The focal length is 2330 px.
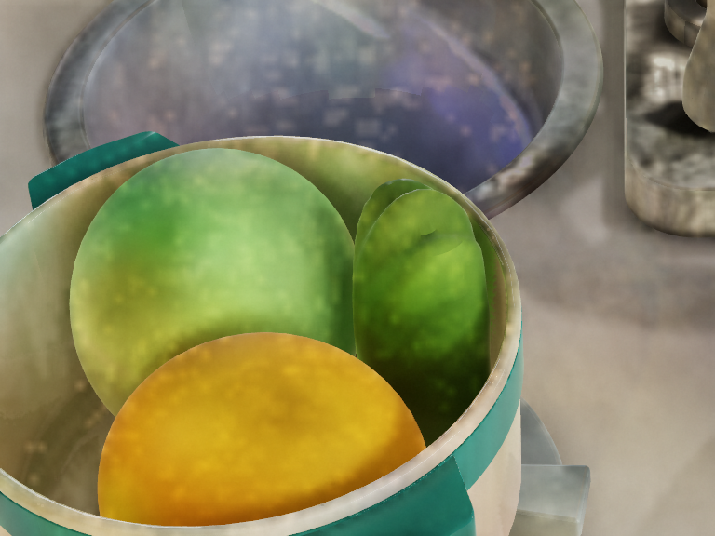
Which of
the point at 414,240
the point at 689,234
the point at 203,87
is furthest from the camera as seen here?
the point at 203,87

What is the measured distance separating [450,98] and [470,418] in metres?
0.30

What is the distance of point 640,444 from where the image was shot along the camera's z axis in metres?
0.57

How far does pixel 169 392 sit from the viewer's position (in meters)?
0.47

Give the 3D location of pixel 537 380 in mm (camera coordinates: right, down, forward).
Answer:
(46, 28, 589)

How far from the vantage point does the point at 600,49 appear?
69.0 cm

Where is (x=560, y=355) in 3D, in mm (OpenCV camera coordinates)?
(52, 23, 595)

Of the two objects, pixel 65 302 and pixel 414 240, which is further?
pixel 65 302

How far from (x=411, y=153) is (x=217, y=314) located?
268mm

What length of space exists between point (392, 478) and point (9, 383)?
11.6 centimetres

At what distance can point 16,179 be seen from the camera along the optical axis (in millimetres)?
673

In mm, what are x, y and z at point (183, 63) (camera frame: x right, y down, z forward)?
(-56, -66, 747)

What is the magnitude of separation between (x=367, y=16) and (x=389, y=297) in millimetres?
283

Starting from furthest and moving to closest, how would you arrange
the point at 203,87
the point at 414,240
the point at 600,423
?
the point at 203,87, the point at 600,423, the point at 414,240

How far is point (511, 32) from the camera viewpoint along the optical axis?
28.65 inches

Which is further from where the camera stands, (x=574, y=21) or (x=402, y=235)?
(x=574, y=21)

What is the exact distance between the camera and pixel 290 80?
2.498 ft

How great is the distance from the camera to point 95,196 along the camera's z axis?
531mm

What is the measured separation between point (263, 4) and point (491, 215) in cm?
15.2

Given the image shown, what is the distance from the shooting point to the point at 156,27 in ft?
2.42

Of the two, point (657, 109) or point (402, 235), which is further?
point (657, 109)

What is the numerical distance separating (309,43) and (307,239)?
267 millimetres

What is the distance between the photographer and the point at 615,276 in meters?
0.62
